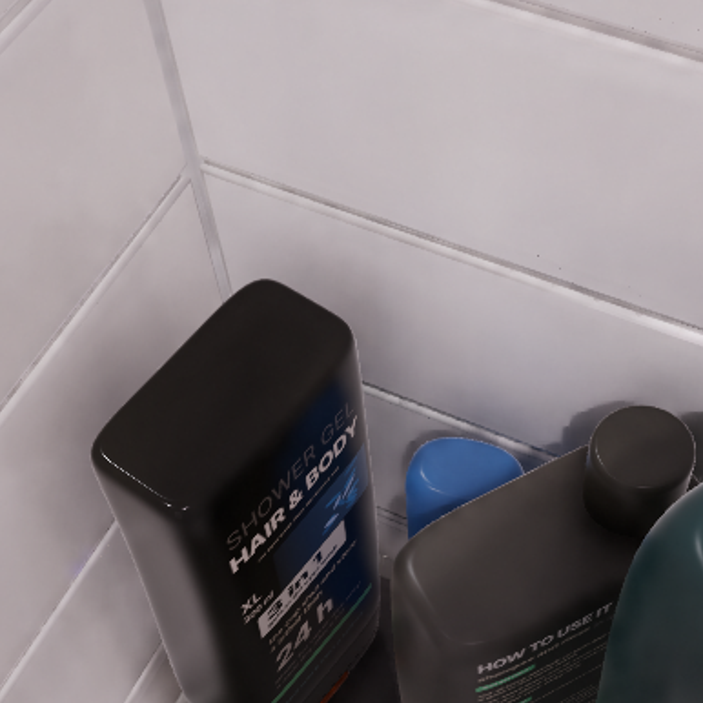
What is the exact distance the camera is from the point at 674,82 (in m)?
0.233

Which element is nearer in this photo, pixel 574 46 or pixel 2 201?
pixel 574 46

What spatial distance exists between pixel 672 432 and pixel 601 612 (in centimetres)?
4.8

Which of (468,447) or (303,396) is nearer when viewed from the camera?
(303,396)

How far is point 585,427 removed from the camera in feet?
1.083

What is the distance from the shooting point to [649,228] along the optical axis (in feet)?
0.865

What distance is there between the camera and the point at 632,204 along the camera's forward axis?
261 mm

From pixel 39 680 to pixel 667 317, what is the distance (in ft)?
0.639

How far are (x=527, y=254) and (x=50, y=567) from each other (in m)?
0.148

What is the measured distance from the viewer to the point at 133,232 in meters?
0.313

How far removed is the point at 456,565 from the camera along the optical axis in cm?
29.4

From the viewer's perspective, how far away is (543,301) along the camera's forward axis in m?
0.299

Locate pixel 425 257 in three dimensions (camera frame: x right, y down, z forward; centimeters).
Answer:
(1.9, -2.3, 30.9)

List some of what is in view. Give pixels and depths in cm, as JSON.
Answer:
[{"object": "black bottle", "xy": [221, 521], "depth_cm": 28.9}]

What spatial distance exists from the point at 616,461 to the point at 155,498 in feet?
0.349

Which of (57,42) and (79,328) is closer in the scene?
(57,42)

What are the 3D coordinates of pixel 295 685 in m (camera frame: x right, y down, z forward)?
(-0.018, 0.105, 0.383)

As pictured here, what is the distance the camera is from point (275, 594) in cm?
33.4
